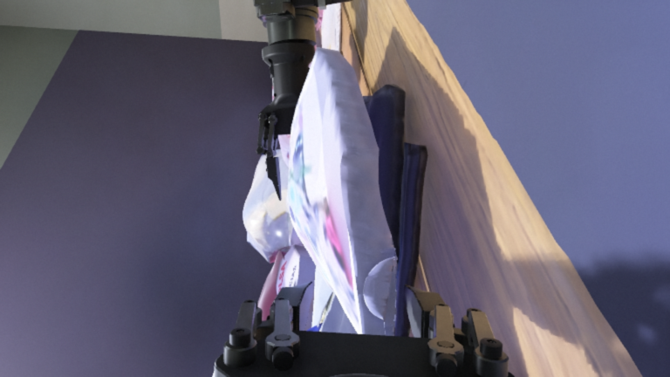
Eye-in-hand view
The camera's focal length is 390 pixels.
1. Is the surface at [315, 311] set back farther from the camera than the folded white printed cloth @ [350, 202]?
yep
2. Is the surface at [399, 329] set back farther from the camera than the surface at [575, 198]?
yep
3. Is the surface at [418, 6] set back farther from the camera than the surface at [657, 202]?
yep
